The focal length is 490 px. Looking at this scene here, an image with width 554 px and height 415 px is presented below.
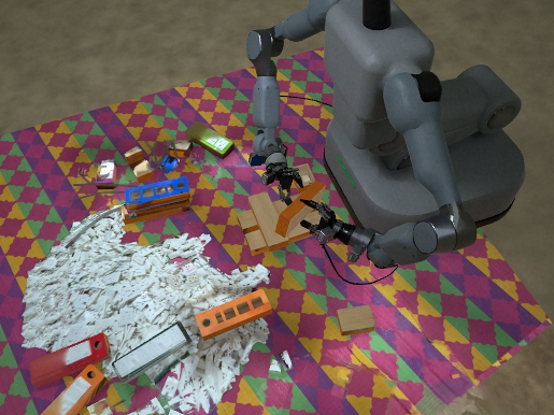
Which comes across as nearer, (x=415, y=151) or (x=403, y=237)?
(x=415, y=151)

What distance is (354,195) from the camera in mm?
1728

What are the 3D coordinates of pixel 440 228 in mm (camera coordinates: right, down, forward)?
(371, 48, 1128)

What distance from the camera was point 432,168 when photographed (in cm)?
115.5

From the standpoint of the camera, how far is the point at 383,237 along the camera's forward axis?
1.434m

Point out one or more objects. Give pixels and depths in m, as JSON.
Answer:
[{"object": "long red box", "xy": [97, 346], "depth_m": 1.556}, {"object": "long wooden block", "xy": [266, 209], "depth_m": 1.836}, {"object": "lime green box", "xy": [219, 149], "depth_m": 2.070}, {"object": "long green-rimmed box", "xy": [153, 345], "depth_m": 1.526}, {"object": "long orange box", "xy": [67, 408], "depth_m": 1.464}]

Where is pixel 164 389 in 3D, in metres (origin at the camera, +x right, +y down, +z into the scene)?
(-0.352, 0.568, 1.518)

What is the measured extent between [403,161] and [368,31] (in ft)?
1.712

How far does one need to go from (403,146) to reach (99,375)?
4.001 feet

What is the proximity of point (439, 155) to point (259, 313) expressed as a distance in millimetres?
766

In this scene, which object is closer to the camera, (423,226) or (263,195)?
(423,226)

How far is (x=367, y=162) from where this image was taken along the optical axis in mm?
1701

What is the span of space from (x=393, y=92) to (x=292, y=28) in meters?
0.534

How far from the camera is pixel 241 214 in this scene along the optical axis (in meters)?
1.873

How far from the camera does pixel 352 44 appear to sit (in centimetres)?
126.3

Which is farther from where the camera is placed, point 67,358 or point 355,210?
point 355,210

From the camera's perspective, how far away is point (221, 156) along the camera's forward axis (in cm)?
208.0

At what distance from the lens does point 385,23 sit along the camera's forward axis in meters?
1.248
